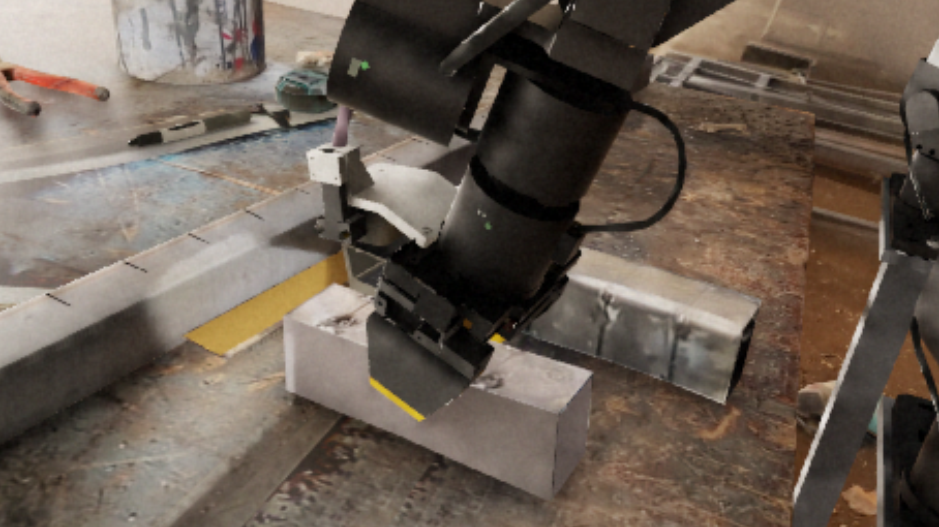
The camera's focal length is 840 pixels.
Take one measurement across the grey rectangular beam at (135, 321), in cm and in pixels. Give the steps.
Real size ≈ 6.3 cm
Edge pixels: (105, 267), (155, 357)
Size in the image = √((155 - 105)² + (357 - 267)²) = 103 px
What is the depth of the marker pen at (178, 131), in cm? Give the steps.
Real size ≈ 13.5 cm
Edge pixels: (126, 144), (250, 114)
Size in the image = √((250 - 126)² + (144 - 114)²) = 128 px
Depth = focal length · real size / size in the image = 840 · 13.5 / 128 = 88.6 cm
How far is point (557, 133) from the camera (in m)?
0.350
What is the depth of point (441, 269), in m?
0.405
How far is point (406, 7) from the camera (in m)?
0.344
